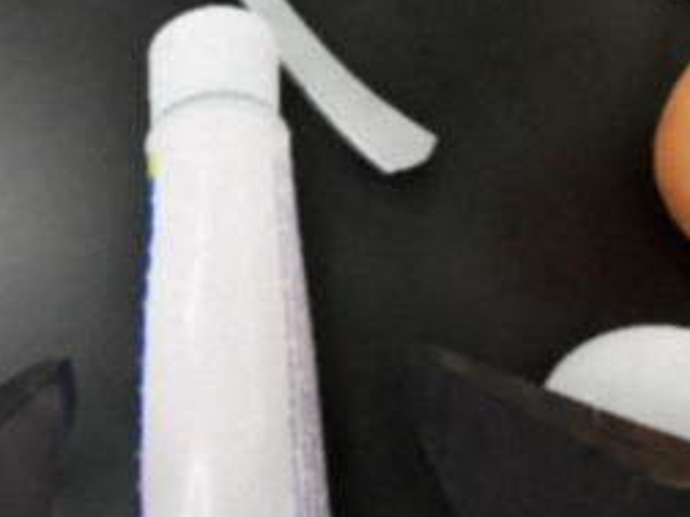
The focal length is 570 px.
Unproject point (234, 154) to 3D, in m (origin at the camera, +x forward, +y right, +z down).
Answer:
(0.113, -0.023, -0.020)

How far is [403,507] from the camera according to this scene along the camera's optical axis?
0.128 metres

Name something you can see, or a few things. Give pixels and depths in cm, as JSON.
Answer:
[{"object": "toothpaste tube", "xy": [256, 441], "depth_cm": 9.4}, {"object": "fork", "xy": [308, 69], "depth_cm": 16.2}]

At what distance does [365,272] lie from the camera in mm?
148

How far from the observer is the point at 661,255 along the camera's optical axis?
16.6cm

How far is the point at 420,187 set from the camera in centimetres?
16.0

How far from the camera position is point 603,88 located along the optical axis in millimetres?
183

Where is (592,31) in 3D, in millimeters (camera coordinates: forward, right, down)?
(190, 65, -62)

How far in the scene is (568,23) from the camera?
0.189m

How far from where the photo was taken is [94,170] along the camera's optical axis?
14.2 cm

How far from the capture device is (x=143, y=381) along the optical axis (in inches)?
3.89

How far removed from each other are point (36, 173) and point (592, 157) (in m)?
0.146
